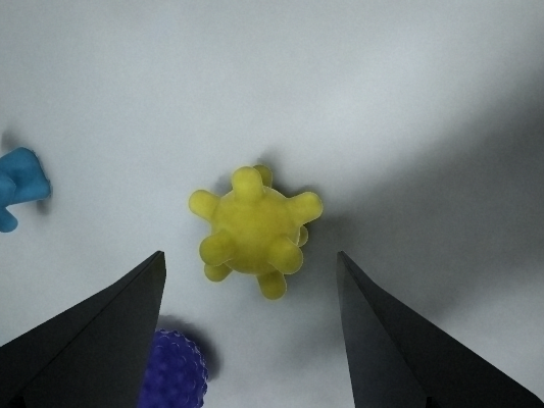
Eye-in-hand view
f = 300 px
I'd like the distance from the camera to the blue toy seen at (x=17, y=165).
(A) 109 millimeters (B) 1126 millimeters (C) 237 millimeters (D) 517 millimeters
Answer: C
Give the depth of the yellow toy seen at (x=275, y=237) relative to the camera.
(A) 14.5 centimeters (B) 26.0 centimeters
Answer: A
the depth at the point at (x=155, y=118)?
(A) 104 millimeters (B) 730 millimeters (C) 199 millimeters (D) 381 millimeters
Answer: C
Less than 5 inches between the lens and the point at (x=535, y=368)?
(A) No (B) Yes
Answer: A
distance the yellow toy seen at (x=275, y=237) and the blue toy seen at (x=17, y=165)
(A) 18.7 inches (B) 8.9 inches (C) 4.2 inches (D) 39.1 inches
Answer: B
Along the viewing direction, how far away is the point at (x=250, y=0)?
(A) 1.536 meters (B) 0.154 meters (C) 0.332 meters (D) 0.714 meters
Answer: B
